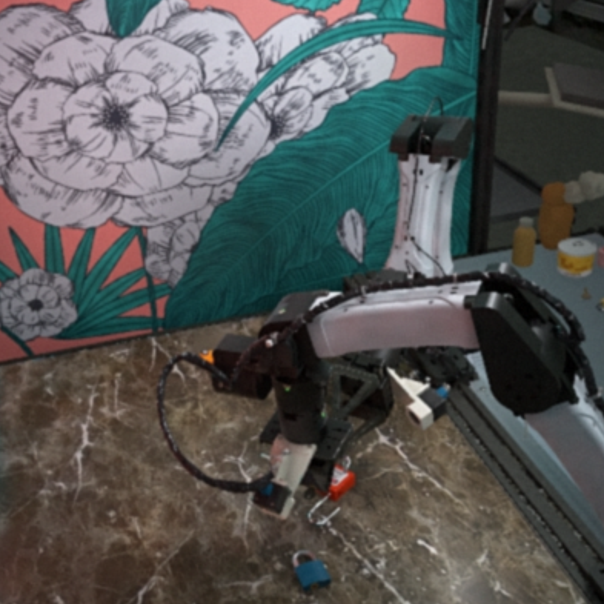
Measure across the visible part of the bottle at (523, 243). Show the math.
Actual span ~ 10.1 cm
Edge pixels: (521, 267), (526, 216)
Apparent span = sqrt((526 - 521)**2 + (267 - 216)**2) = 51 px
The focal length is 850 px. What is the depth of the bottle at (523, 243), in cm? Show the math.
Distance from the camera = focal length * actual span / apparent span = 850 * 10.1 / 51 = 168.3 cm
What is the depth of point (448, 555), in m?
1.083
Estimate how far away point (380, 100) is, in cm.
157.3
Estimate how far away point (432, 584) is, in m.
1.046
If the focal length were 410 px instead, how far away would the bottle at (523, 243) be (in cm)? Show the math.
Distance from the camera = focal length * actual span / apparent span = 410 * 10.1 / 51 = 81.2 cm
